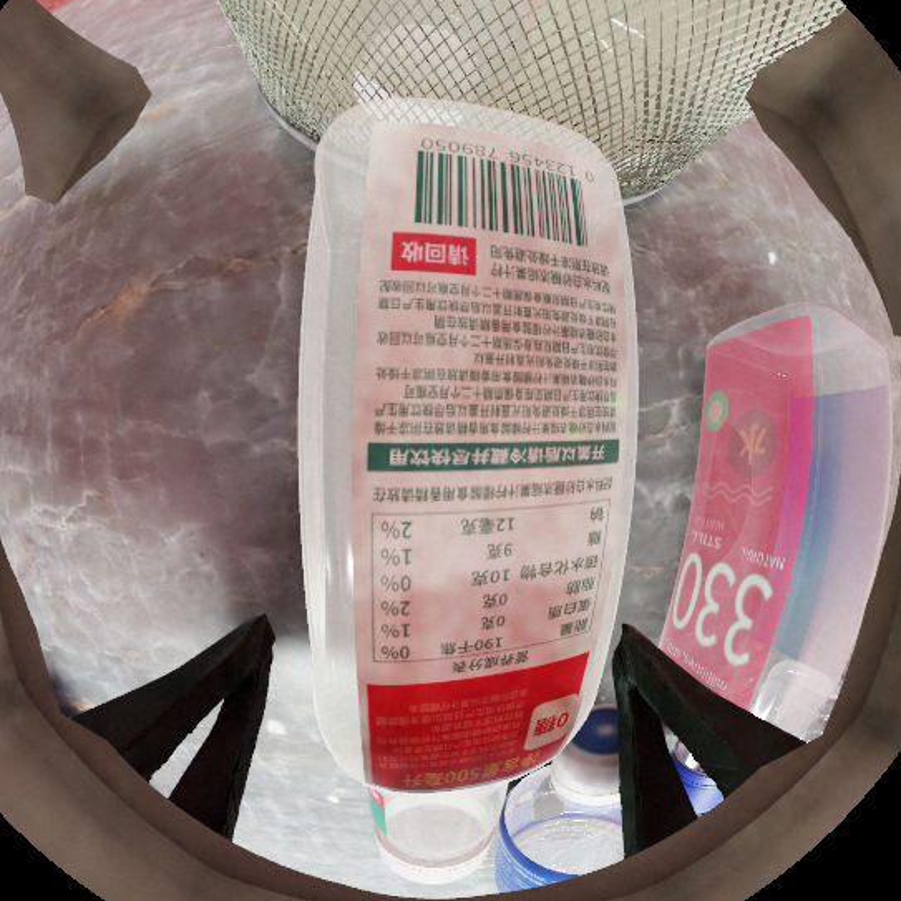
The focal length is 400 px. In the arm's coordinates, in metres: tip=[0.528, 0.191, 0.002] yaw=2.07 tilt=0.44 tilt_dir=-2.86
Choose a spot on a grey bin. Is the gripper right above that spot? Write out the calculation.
Grey bin: pixel (687, 145)
Spot straight below the gripper: (435, 620)
Error right in the picture ≈ 0.067 m
Error up in the picture ≈ 0.141 m
Picture right, in the arm's axes = (cos(yaw), sin(yaw)) = (cos(2.07), sin(2.07)) = (-0.479, 0.878)
Picture up, in the arm's axes = (-sin(yaw), cos(yaw)) = (-0.878, -0.479)
Move = error right · picture right + error up · picture up = 0.067 · (-0.479, 0.878) + 0.141 · (-0.878, -0.479) = (-0.156, -0.009) m
New position = tip + move = (0.528, 0.191) + (-0.156, -0.009) = (0.372, 0.182) m
Distance to move = √((-0.156)² + (-0.009)²) = 0.156 m
Lined up (within 0.02 m)? 0.156 ≥ 0.02, so no
